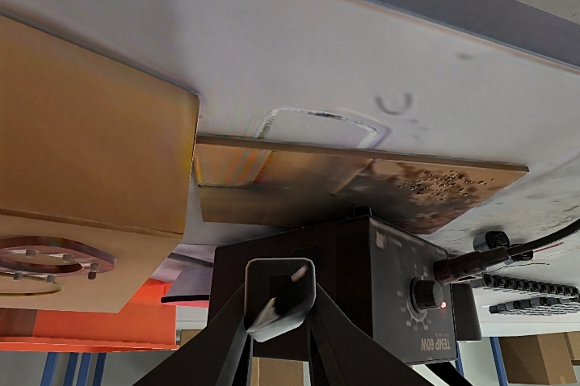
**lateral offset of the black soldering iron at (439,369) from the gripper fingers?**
0.130 metres right.

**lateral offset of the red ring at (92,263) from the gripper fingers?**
0.060 metres left.

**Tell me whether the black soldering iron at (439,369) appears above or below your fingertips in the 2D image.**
Below.

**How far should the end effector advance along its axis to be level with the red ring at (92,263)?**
Around 0.008 metres.

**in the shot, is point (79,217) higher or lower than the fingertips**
Higher.

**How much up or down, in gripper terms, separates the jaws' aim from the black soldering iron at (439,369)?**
0.187 metres down.

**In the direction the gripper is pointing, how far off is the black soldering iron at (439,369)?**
Around 0.109 metres.

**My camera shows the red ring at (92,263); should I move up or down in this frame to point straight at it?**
Up.

